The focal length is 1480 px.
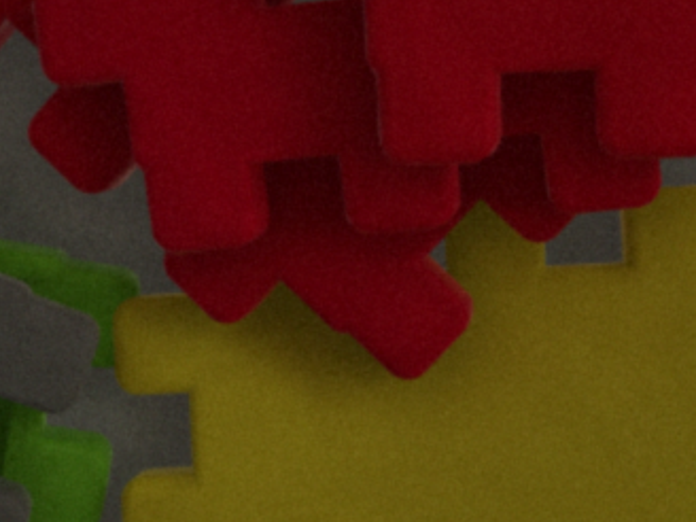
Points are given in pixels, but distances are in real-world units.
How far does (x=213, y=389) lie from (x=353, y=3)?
1.37 inches

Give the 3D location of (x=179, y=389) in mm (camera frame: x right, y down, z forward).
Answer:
(-13, 10, 120)

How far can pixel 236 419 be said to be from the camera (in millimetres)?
119

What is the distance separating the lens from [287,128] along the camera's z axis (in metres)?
0.10

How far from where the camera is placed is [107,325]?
0.12m

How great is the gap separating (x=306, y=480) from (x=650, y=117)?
0.04 metres

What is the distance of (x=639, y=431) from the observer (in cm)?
11.6

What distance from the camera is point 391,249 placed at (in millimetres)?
109

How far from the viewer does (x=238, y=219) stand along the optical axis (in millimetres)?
105

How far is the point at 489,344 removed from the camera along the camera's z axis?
11.7cm

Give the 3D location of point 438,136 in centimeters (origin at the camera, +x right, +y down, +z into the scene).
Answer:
(0.6, -0.8, 9.6)

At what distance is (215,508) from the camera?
0.12m

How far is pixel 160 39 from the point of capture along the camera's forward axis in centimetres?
10.4

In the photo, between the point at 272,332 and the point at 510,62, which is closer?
the point at 510,62

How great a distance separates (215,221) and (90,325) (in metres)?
0.02

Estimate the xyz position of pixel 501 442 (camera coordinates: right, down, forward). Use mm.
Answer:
(12, 14, 117)

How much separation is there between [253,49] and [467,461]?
37mm

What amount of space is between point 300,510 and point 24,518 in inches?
0.83
